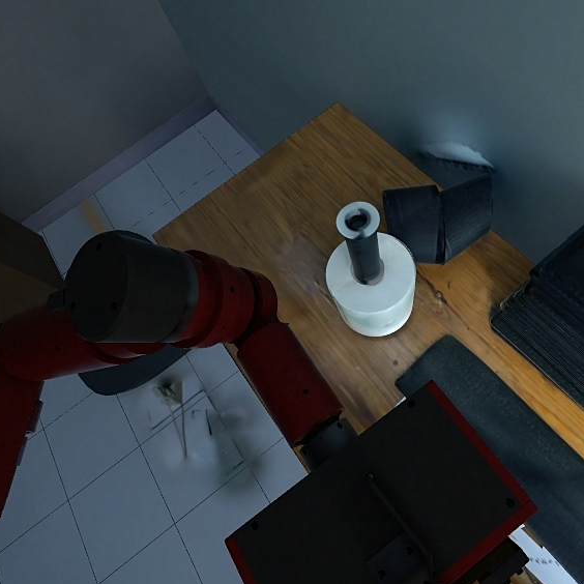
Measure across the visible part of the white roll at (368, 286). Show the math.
Actual size ≈ 9.9 cm
Edges: (332, 296), (416, 274)
Apparent size = √((416 − 332)² + (296 − 274)²) = 87 px
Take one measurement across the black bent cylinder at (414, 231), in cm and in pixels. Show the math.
Actual size ≈ 9.8 cm
Edges: (410, 187), (418, 262)
Apparent size = √((418 − 410)² + (262 − 187)²) = 75 px
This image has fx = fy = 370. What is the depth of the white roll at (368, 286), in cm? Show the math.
Distance from the camera = focal length × actual size ÷ apparent size = 370 × 9.9 ÷ 87 = 42.1 cm
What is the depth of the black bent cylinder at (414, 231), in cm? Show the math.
Distance from the camera = focal length × actual size ÷ apparent size = 370 × 9.8 ÷ 75 = 48.3 cm
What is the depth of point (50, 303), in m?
0.21
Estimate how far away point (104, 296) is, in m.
0.18
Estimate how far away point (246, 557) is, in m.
0.20
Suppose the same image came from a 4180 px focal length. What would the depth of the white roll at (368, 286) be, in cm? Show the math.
Distance from the camera = focal length × actual size ÷ apparent size = 4180 × 9.9 ÷ 87 = 475.7 cm
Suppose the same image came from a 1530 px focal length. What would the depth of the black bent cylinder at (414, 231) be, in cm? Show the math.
Distance from the camera = focal length × actual size ÷ apparent size = 1530 × 9.8 ÷ 75 = 199.9 cm
